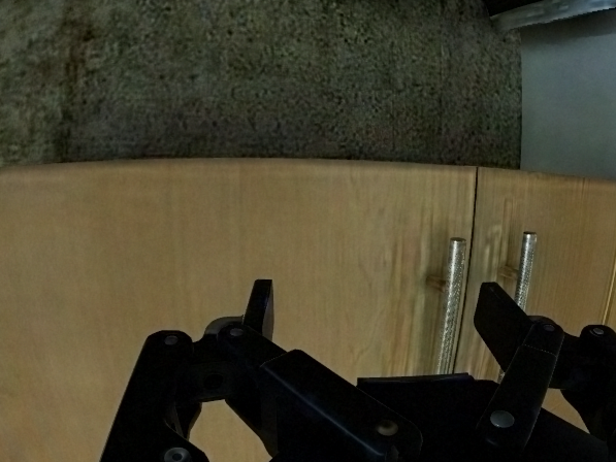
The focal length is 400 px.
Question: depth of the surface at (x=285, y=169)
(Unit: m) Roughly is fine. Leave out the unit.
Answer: 0.24

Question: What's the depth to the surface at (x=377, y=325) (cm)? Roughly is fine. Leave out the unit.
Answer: 29

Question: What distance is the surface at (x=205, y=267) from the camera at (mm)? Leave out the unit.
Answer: 236

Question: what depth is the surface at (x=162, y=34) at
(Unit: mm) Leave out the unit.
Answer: 452

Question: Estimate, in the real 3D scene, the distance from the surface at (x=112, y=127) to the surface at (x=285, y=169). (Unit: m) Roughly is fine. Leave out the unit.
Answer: 0.33

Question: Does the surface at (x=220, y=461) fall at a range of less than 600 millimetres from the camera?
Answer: yes

